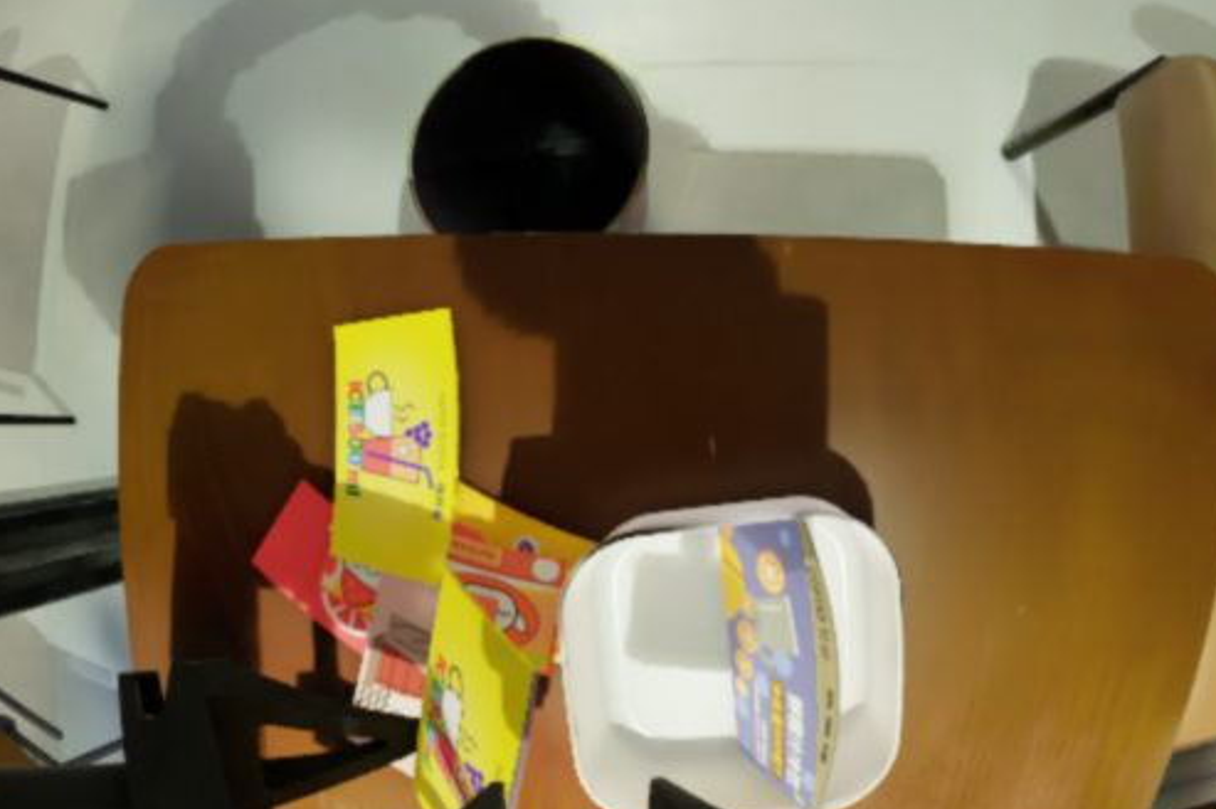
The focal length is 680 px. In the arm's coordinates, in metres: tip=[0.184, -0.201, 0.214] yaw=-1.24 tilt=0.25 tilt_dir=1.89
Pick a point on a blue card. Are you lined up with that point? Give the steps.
Blue card: pixel (760, 593)
Going straight down, the gripper lands at: (651, 593)
Gap right in the image ≈ 0.043 m
Gap up in the image ≈ 0.011 m
Image right, in the arm's axes = (cos(yaw), sin(yaw)) = (cos(-1.24), sin(-1.24)) = (0.325, -0.946)
Image up, in the arm's axes = (-sin(yaw), cos(yaw)) = (0.946, 0.325)
Move = gap right × image right + gap up × image up = 0.043 × (0.325, -0.946) + 0.011 × (0.946, 0.325) = (0.024, -0.037) m
Target = tip + move = (0.184, -0.201) + (0.024, -0.037) = (0.208, -0.238) m
Length of the move = √(0.024² + (-0.037)²) = 0.044 m
Lined up (within 0.02 m)? 0.044 ≥ 0.02, so no
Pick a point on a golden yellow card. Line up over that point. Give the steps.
Golden yellow card: pixel (494, 529)
Going straight down, the gripper lands at: (651, 593)
Gap right in the image ≈ -0.068 m
Gap up in the image ≈ 0.024 m
Image right, in the arm's axes = (cos(yaw), sin(yaw)) = (cos(-1.24), sin(-1.24)) = (0.325, -0.946)
Image up, in the arm's axes = (-sin(yaw), cos(yaw)) = (0.946, 0.325)
Move = gap right × image right + gap up × image up = -0.068 × (0.325, -0.946) + 0.024 × (0.946, 0.325) = (0.001, 0.072) m
Target = tip + move = (0.184, -0.201) + (0.001, 0.072) = (0.185, -0.129) m
Length of the move = √(0.001² + 0.072²) = 0.072 m
Lined up before the move (within 0.02 m)? 0.072 ≥ 0.02, so no
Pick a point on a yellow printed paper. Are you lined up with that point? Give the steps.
Yellow printed paper: pixel (460, 748)
Going straight down, the gripper lands at: (651, 593)
Gap right in the image ≈ -0.045 m
Gap up in the image ≈ -0.021 m
Image right, in the arm's axes = (cos(yaw), sin(yaw)) = (cos(-1.24), sin(-1.24)) = (0.325, -0.946)
Image up, in the arm's axes = (-sin(yaw), cos(yaw)) = (0.946, 0.325)
Move = gap right × image right + gap up × image up = -0.045 × (0.325, -0.946) + (-0.021) × (0.946, 0.325) = (-0.034, 0.036) m
Target = tip + move = (0.184, -0.201) + (-0.034, 0.036) = (0.150, -0.165) m
Length of the move = √((-0.034)² + 0.036²) = 0.050 m
Lined up (within 0.02 m)? 0.050 ≥ 0.02, so no
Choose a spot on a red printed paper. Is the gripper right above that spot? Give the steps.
Red printed paper: pixel (307, 543)
Going straight down, the gripper lands at: (651, 593)
Gap right in the image ≈ -0.166 m
Gap up in the image ≈ 0.006 m
Image right, in the arm's axes = (cos(yaw), sin(yaw)) = (cos(-1.24), sin(-1.24)) = (0.325, -0.946)
Image up, in the arm's axes = (-sin(yaw), cos(yaw)) = (0.946, 0.325)
Move = gap right × image right + gap up × image up = -0.166 × (0.325, -0.946) + 0.006 × (0.946, 0.325) = (-0.048, 0.159) m
Target = tip + move = (0.184, -0.201) + (-0.048, 0.159) = (0.136, -0.042) m
Length of the move = √((-0.048)² + 0.159²) = 0.166 m
Lined up (within 0.02 m)? 0.166 ≥ 0.02, so no
